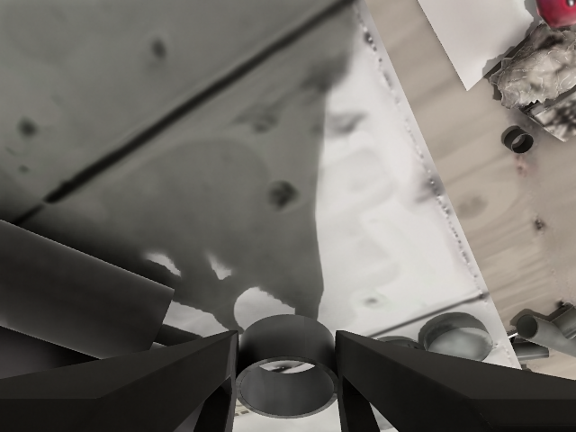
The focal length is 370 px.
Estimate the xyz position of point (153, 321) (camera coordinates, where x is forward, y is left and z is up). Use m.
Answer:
(0.098, 0.035, -0.028)

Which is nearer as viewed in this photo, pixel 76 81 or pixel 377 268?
pixel 76 81

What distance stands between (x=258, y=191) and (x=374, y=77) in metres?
0.040

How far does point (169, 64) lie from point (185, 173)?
0.086ft

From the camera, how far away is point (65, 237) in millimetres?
107

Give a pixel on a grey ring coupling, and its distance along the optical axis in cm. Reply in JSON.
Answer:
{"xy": [290, 402], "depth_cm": 11.3}

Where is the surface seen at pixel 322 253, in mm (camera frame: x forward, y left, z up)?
(109, -10, -11)

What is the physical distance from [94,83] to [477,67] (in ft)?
1.190

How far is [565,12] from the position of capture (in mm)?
297

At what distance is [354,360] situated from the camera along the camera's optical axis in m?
0.080

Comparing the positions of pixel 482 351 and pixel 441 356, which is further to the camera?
pixel 482 351

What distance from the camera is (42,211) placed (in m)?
0.102

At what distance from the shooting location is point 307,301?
12.0 centimetres

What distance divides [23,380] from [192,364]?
0.080 ft

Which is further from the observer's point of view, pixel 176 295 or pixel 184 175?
pixel 176 295

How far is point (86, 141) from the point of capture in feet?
0.301

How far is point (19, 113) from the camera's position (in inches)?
3.47

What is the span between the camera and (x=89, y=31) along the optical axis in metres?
0.079
